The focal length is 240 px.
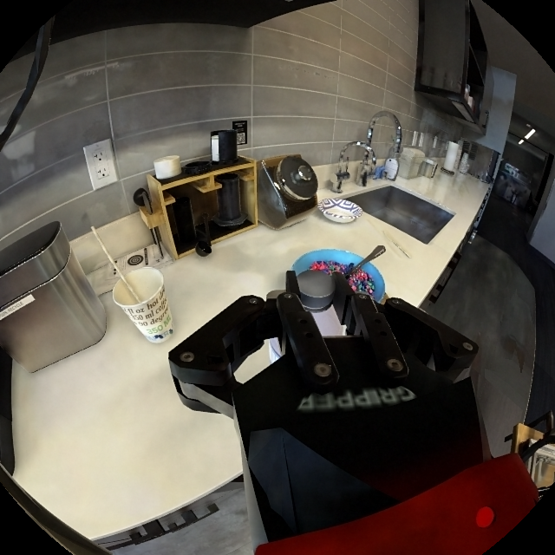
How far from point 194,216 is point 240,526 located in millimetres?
1249

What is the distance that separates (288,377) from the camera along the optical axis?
0.074m

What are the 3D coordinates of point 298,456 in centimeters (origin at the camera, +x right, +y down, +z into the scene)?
(0.4, 3.3, 3.5)

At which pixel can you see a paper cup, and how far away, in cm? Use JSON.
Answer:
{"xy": [150, 278], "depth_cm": 35.9}

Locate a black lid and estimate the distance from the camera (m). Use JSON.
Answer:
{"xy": [206, 166], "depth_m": 0.475}

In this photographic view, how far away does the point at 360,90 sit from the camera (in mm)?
773

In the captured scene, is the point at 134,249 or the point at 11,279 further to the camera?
the point at 134,249

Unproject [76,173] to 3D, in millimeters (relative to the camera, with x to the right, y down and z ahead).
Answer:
(-468, -241, 375)

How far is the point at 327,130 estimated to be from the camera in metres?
0.806

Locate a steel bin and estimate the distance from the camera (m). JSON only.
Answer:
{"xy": [39, 271], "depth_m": 0.223}

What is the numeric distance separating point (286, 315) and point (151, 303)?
0.280m

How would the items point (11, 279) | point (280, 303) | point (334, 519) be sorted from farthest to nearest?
point (11, 279) > point (280, 303) > point (334, 519)

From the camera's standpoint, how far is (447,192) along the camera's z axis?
1184 mm

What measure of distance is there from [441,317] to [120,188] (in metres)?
2.048

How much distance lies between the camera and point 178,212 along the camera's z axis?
1.732 feet

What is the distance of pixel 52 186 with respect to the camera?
0.343 meters

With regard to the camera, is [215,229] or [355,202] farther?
[355,202]

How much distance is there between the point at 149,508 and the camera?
0.547 feet

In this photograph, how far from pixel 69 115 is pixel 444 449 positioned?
669 millimetres

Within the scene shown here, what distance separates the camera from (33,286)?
0.733ft
